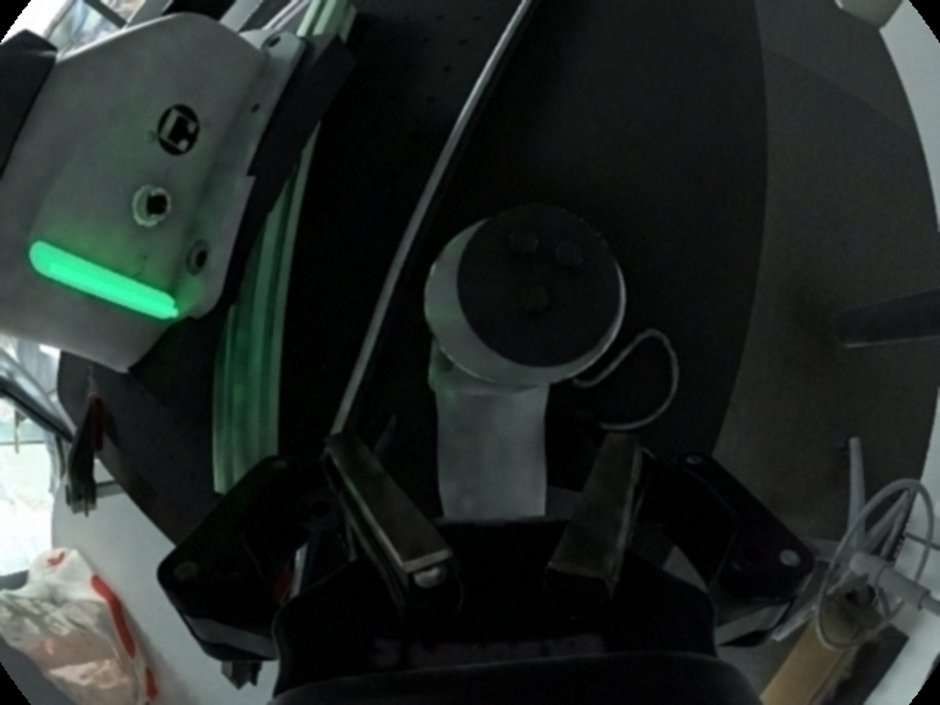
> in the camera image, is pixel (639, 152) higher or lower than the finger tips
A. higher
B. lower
A
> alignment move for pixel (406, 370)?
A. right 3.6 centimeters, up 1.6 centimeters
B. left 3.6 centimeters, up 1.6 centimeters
B
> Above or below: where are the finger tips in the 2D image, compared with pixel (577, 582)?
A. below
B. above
B
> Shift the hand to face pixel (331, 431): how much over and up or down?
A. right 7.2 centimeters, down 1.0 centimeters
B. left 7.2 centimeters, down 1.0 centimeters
B
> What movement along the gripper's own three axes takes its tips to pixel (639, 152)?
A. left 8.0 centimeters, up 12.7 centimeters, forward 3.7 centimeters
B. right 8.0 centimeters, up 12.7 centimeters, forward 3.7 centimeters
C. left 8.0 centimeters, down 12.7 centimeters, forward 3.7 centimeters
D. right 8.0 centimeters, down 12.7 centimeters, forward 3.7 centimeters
B
